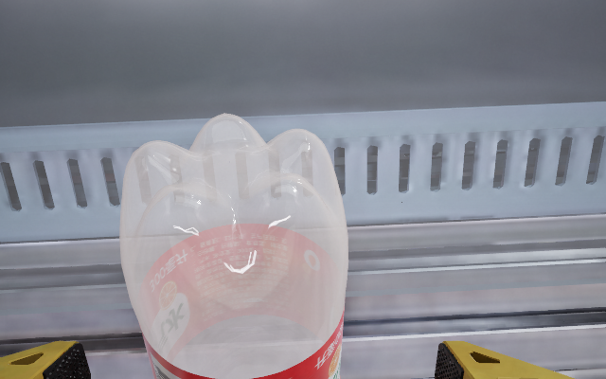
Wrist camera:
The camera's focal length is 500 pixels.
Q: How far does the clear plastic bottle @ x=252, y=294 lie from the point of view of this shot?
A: 104 millimetres
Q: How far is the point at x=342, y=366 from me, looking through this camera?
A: 199 millimetres
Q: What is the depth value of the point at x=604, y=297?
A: 192 millimetres
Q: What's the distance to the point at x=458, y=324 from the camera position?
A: 203 millimetres
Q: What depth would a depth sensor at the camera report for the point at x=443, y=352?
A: 119 millimetres
